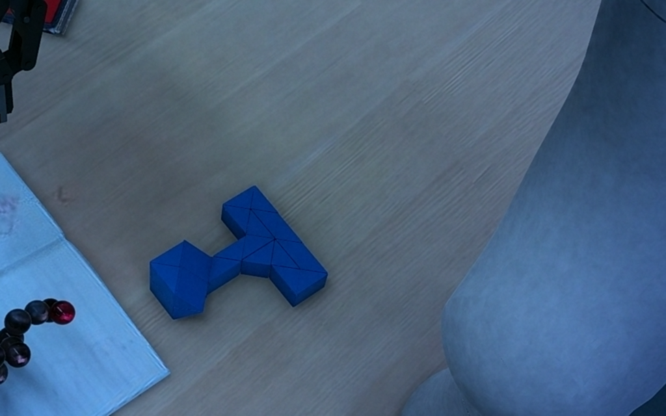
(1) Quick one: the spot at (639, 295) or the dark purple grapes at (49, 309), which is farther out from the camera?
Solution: the dark purple grapes at (49, 309)
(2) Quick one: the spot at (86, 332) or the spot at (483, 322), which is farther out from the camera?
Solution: the spot at (86, 332)
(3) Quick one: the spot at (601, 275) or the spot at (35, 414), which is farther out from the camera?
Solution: the spot at (35, 414)
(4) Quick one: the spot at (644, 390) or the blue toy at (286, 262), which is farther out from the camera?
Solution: the blue toy at (286, 262)
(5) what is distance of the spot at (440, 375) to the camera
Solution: approx. 85.3 cm
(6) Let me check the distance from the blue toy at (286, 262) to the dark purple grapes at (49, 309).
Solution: approx. 19.9 cm
